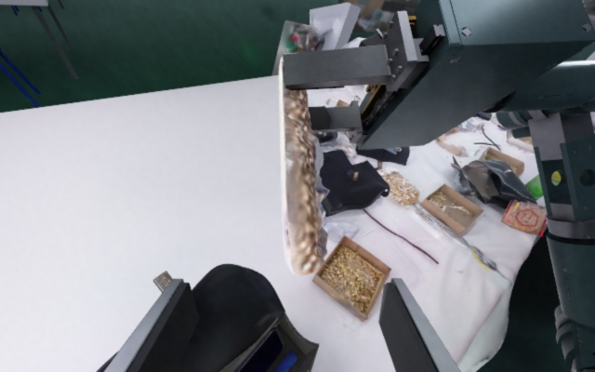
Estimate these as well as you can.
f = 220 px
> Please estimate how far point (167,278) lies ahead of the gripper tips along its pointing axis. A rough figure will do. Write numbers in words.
fifteen centimetres
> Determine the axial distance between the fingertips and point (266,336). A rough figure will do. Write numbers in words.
nineteen centimetres
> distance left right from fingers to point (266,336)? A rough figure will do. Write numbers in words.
left: five centimetres
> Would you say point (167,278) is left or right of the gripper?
left
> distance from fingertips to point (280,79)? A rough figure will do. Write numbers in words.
thirteen centimetres
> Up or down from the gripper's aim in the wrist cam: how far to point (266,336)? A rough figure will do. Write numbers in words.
down: thirty-three centimetres
